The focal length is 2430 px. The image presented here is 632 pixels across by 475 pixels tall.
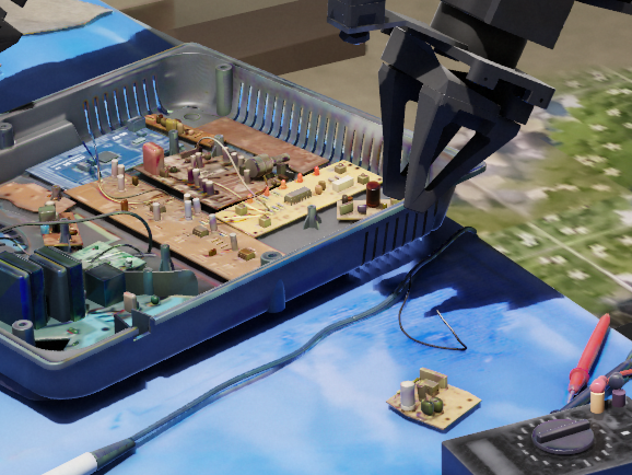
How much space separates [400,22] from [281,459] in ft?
0.850

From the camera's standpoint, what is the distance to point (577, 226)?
10.453ft

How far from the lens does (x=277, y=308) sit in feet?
4.924

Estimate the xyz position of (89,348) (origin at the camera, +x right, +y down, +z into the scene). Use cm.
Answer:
(-13.0, 6.4, 139.3)

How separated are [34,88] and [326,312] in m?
0.425

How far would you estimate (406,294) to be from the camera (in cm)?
153.4

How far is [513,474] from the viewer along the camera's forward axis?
4.269 feet

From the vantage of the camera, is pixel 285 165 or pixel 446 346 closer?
pixel 446 346

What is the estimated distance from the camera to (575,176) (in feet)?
10.900

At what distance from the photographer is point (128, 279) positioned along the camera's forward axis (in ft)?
4.957

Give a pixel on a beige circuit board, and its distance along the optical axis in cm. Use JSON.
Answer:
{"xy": [424, 394], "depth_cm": 140.5}

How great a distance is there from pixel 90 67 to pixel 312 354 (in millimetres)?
484

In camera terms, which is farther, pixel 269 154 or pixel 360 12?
pixel 269 154

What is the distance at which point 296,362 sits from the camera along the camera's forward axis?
4.798ft

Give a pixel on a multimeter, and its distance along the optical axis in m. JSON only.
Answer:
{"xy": [606, 438], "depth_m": 1.332}

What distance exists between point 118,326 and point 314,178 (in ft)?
0.896

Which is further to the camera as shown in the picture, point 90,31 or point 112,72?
point 90,31

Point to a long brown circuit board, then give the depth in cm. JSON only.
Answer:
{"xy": [168, 221], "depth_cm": 160.3}

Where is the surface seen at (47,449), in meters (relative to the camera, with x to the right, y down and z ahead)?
(-0.153, 0.120, 1.383)

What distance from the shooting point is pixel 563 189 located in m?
3.285
